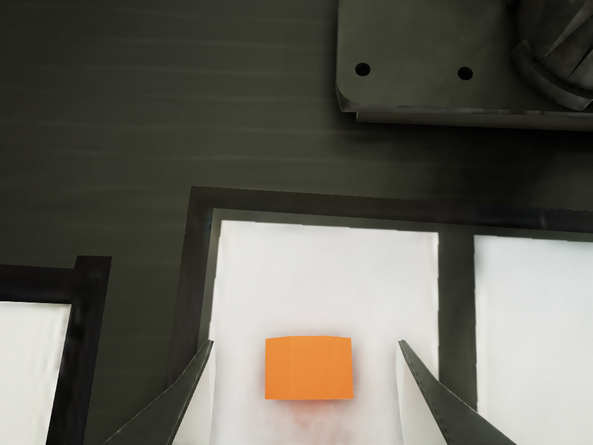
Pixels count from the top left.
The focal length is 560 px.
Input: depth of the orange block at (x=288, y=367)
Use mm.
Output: Around 182 mm
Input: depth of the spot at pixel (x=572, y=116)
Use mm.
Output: Around 226 mm
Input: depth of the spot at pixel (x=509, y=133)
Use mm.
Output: Around 238 mm
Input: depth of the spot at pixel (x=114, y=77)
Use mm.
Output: Around 246 mm
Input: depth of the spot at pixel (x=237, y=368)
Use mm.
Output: Around 210 mm
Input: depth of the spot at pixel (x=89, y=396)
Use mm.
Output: Around 207 mm
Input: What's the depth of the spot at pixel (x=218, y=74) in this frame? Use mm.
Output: Around 246 mm
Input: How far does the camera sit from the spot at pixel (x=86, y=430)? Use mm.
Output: Around 204 mm
